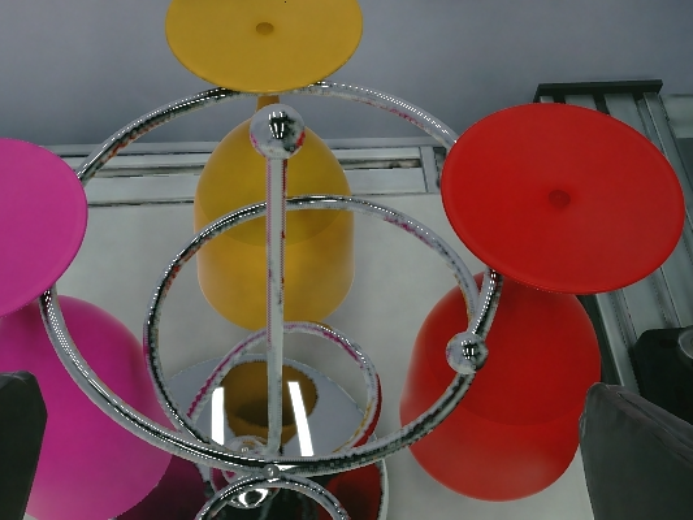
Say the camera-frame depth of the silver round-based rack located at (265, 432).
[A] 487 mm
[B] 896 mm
A
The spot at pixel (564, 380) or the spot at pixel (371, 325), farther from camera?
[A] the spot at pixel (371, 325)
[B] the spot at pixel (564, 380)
A
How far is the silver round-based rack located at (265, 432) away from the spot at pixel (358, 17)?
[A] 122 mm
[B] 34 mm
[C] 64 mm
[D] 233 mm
D
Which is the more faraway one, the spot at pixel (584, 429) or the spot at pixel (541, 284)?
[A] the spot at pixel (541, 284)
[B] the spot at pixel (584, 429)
A
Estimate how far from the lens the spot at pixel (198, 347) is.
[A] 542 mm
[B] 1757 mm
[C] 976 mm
A
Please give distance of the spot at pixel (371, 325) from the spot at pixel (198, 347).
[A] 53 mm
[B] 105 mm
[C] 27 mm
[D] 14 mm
B
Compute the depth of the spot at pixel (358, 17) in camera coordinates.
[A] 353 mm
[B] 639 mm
A
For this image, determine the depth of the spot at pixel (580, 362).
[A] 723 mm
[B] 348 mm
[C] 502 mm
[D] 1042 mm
B
